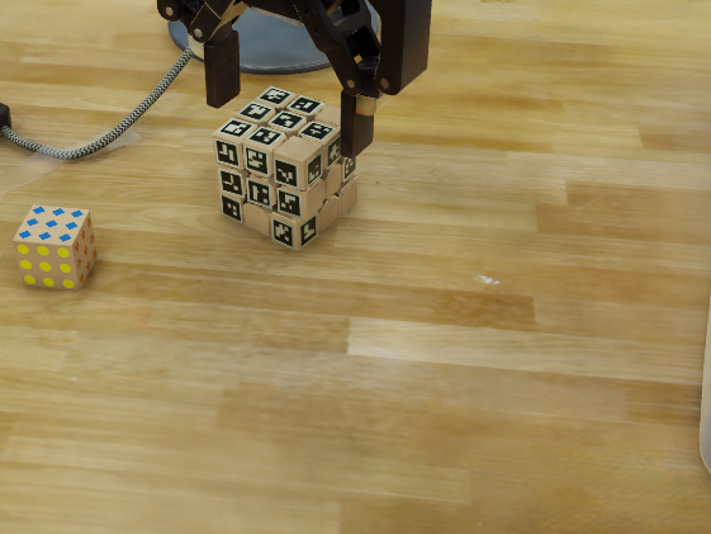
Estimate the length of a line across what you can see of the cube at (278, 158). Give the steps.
Actual span ≈ 7.6 cm
Opposite edges: (239, 111), (331, 221)
Span in pixels = √((331 - 239)² + (221 - 111)²) = 143 px
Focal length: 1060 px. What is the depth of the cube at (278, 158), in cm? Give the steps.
Distance = focal length · actual span / span in pixels = 1060 · 7.6 / 143 = 56.3 cm
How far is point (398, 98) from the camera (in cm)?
68.6
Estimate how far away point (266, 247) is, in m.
0.563
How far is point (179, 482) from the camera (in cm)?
44.1
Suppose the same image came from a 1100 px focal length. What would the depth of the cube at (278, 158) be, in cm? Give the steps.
Distance = focal length · actual span / span in pixels = 1100 · 7.6 / 143 = 58.5 cm
